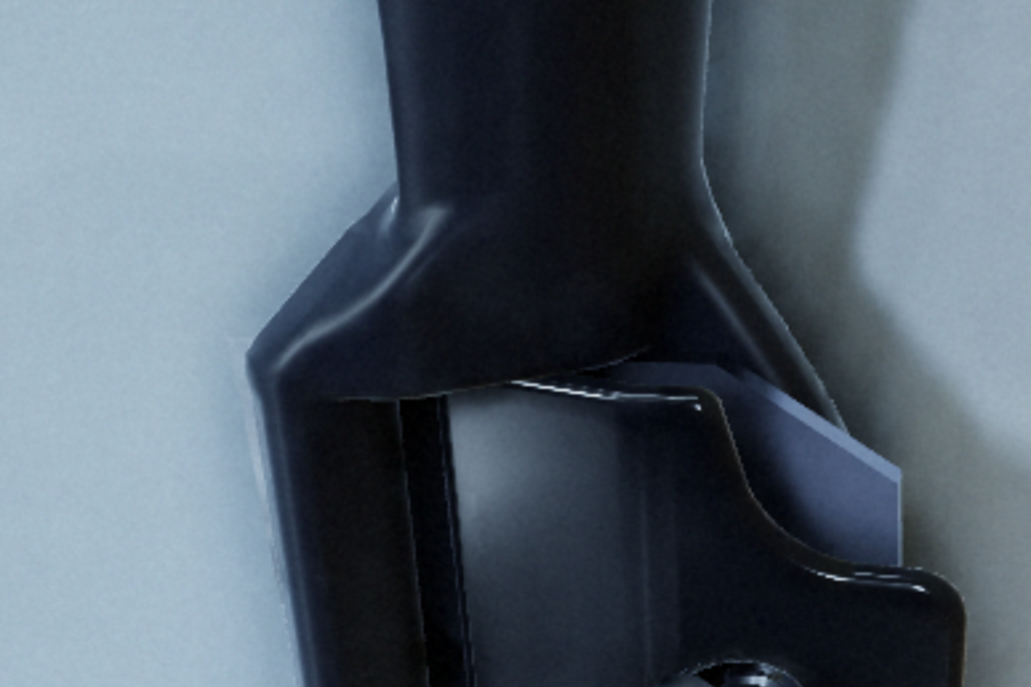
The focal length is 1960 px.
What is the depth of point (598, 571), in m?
0.12
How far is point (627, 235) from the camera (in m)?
0.11
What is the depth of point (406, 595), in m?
0.12
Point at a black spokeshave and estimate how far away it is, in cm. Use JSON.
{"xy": [571, 379], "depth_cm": 11.1}
